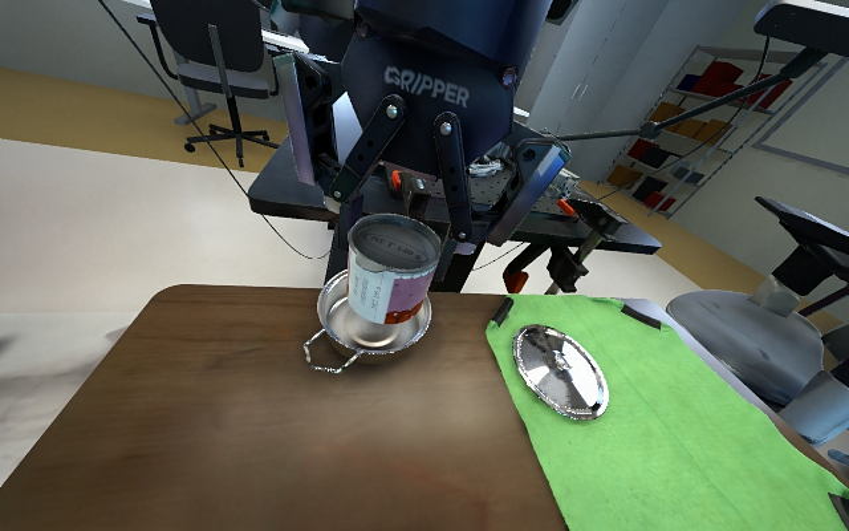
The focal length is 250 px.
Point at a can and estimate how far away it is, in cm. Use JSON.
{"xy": [385, 288], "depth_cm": 15.8}
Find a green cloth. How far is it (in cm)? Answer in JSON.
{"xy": [652, 433], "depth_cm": 22.3}
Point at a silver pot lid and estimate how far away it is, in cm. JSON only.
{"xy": [583, 397], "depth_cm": 23.0}
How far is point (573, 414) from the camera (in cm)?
21.3
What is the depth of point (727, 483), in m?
0.21
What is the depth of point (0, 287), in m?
0.83
